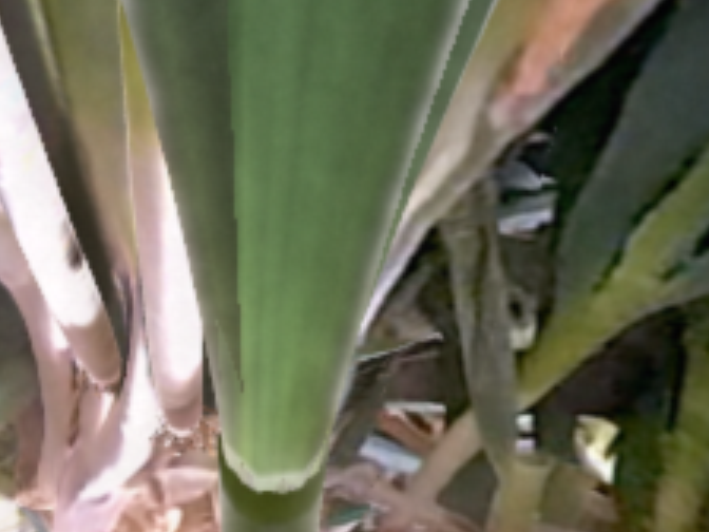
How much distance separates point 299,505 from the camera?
8.1 centimetres

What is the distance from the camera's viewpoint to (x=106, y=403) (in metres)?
0.283

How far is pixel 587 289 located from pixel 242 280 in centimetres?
23.2

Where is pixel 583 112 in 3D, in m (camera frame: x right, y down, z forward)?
(0.066, -0.047, 0.183)

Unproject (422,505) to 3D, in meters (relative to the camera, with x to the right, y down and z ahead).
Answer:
(0.034, 0.135, 0.358)

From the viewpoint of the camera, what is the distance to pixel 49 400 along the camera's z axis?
31.1 cm

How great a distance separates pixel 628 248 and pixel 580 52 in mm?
106

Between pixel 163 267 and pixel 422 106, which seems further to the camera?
pixel 163 267

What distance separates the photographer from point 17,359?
0.305m

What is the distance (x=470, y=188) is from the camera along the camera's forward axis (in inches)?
7.72

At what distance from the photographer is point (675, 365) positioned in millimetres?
281

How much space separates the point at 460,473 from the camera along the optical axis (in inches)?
13.54

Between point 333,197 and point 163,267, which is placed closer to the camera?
point 333,197

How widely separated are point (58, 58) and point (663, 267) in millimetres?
223

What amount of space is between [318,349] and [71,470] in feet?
0.941

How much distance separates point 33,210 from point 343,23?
178 millimetres

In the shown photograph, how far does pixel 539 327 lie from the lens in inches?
10.82

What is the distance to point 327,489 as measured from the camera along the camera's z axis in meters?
0.345

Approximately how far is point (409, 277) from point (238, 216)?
18.2 centimetres

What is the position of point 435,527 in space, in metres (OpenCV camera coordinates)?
(0.042, 0.150, 0.369)
